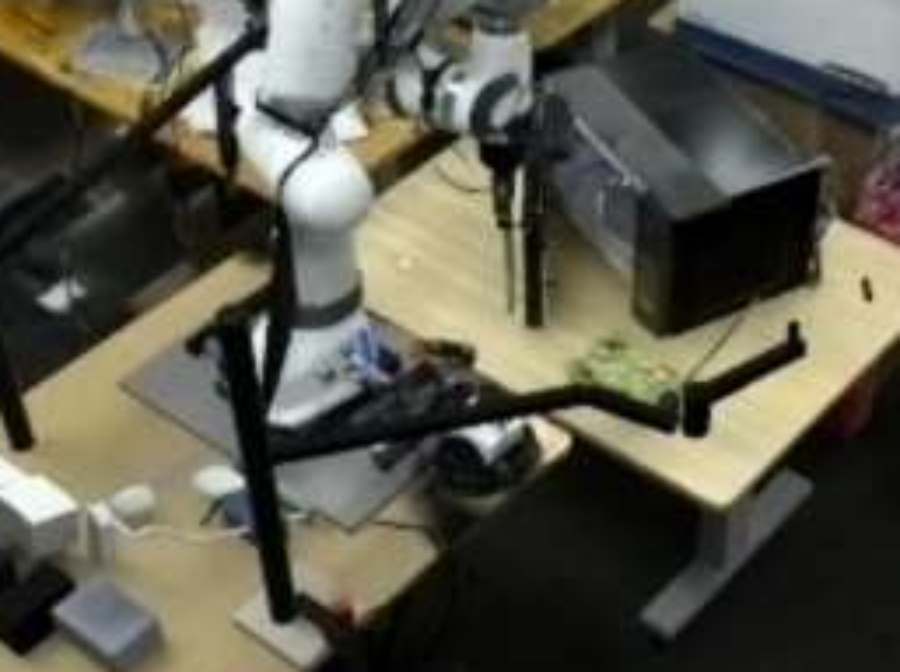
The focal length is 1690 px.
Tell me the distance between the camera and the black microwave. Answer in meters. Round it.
About 2.7 m from the camera.
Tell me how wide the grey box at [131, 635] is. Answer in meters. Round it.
Close to 0.1 m.
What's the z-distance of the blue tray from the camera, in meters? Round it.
Estimated at 3.1 m.
